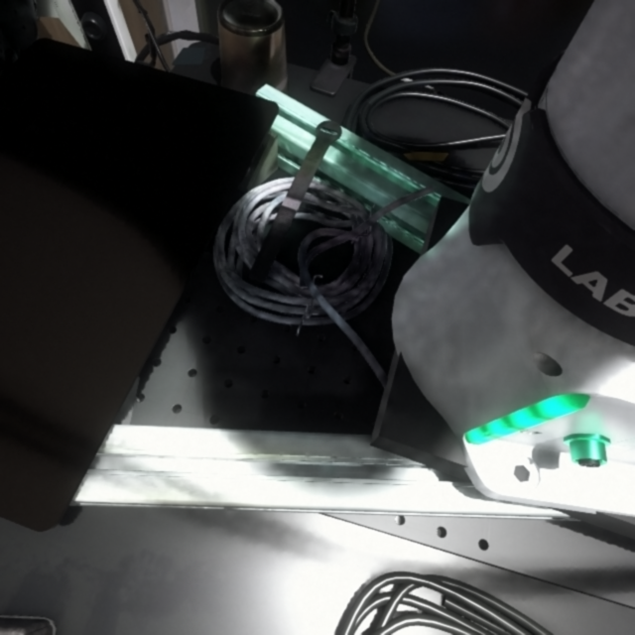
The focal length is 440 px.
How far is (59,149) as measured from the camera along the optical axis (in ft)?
0.976

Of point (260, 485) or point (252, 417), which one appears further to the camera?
point (252, 417)

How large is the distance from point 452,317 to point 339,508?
11.5 cm

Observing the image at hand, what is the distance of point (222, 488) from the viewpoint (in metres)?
0.229

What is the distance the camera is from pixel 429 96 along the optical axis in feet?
1.490

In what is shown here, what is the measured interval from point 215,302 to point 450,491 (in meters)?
0.198

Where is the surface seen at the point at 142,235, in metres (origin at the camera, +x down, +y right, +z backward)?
(-0.050, -0.107, -0.272)

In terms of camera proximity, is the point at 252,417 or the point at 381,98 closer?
the point at 252,417

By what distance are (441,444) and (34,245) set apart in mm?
259

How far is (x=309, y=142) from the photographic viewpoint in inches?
13.70

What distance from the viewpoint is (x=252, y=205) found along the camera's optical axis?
13.25 inches

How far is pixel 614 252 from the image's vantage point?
0.399 ft

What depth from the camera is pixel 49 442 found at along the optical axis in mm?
219

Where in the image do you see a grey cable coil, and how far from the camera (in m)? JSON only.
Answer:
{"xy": [228, 276], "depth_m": 0.313}

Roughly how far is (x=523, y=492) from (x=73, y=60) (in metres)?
0.414

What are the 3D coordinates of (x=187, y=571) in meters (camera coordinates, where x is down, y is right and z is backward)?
(0.146, -0.075, -0.254)

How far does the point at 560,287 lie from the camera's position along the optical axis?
142 millimetres

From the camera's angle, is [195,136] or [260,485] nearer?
[260,485]
